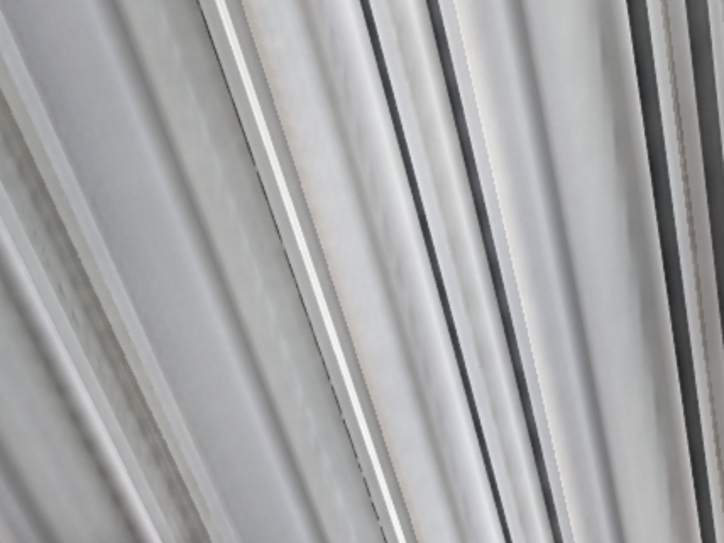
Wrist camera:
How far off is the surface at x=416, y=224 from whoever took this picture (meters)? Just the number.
0.096
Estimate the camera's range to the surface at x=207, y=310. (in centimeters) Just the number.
9.0
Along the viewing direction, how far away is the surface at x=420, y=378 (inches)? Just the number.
4.1
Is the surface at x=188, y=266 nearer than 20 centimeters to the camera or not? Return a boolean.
True
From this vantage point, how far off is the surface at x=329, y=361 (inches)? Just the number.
3.7
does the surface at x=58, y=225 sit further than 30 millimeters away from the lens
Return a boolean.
True
